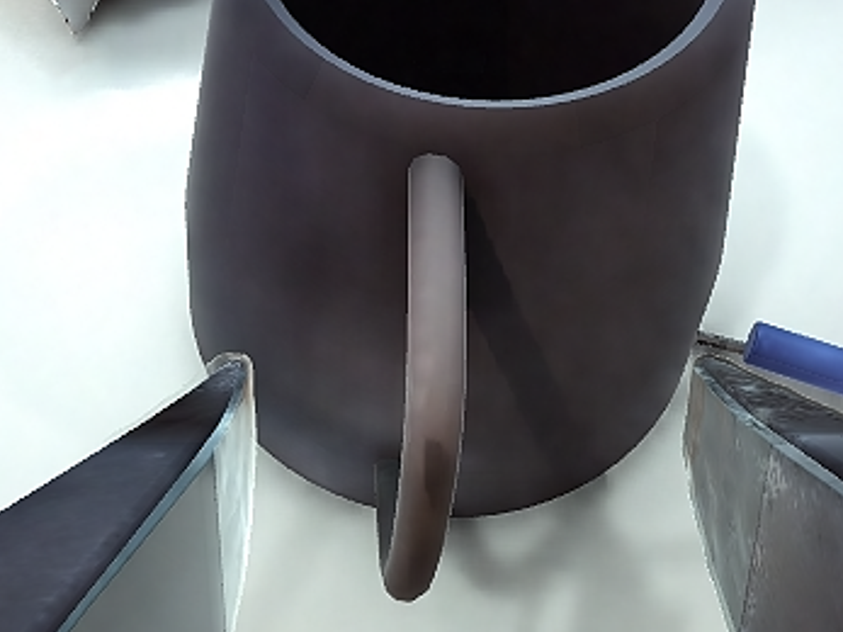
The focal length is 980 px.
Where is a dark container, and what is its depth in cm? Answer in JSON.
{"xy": [397, 254], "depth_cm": 20.0}
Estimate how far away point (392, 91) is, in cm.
17.5
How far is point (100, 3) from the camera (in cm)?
40.2
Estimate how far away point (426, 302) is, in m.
0.166
